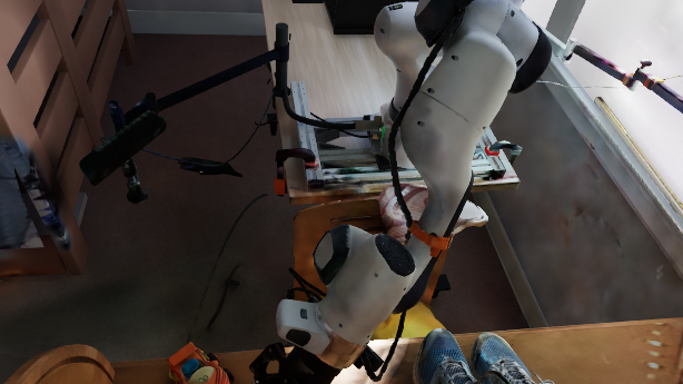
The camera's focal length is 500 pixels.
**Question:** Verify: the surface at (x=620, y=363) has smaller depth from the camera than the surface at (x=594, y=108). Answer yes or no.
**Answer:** yes

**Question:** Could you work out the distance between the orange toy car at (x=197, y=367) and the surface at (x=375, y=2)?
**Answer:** 4.3 feet

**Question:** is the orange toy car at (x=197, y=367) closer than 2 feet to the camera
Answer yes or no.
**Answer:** no

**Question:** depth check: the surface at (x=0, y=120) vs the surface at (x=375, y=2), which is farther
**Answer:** the surface at (x=375, y=2)

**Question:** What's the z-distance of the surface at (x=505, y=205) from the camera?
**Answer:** 6.8 feet

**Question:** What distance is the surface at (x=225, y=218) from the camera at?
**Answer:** 6.9 feet

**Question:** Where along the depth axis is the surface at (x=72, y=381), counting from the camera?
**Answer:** 2.3 feet

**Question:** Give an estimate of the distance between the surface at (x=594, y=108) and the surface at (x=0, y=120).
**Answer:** 5.4 feet

